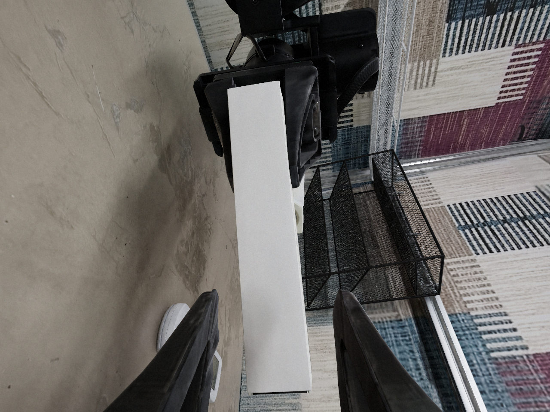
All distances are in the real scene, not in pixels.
The estimated distance from the point at column 245, row 227 to the point at column 144, row 68 is 29 cm.
Weighing the point at column 87, row 212 against the point at column 195, row 306 for camera distance, the nearer is the point at column 195, row 306.
Measured from the camera, the farther of the point at column 3, row 186 and the point at column 173, row 168 is the point at column 173, row 168.
Out of the point at column 245, row 227 and the point at column 144, row 68, the one further from the camera is the point at column 144, row 68.
A straight line from the point at column 87, row 212 to the point at column 203, row 85 would be 13 cm long.
The point at column 195, row 306 and the point at column 173, row 168 sit about 31 cm from each other.
The z-distance from the camera to the point at column 203, row 85 is 22 cm.
